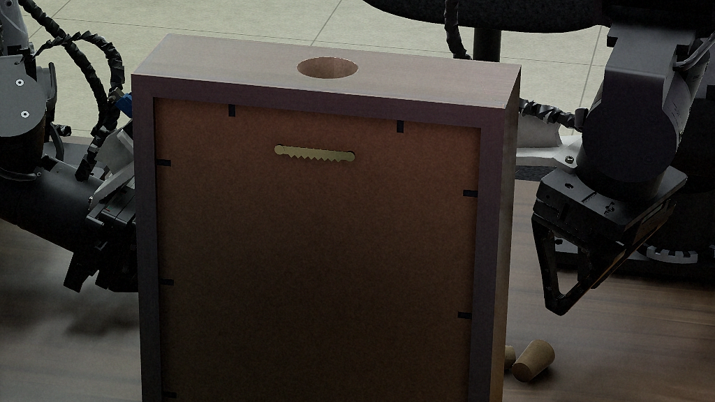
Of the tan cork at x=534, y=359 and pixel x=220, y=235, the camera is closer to pixel x=220, y=235.
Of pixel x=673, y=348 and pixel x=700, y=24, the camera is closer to pixel x=700, y=24.
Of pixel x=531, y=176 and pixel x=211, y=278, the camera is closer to pixel x=211, y=278.
